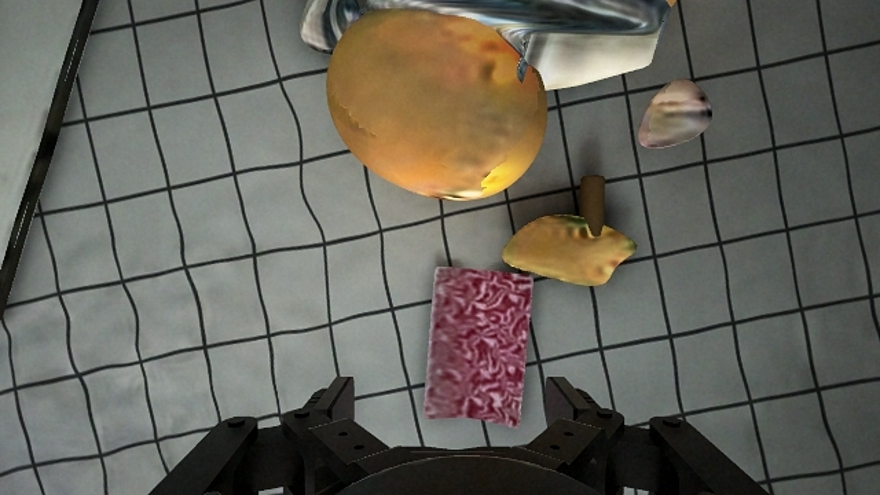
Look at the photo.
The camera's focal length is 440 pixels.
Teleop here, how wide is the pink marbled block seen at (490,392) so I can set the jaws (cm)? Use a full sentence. For the pink marbled block seen at (490,392), the width is 5.5 cm.
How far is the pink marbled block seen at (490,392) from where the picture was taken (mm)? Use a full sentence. In this image, the depth of the pink marbled block seen at (490,392) is roughly 252 mm.
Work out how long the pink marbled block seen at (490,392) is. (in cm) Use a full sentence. Along its longest axis, the pink marbled block seen at (490,392) measures 8.6 cm.
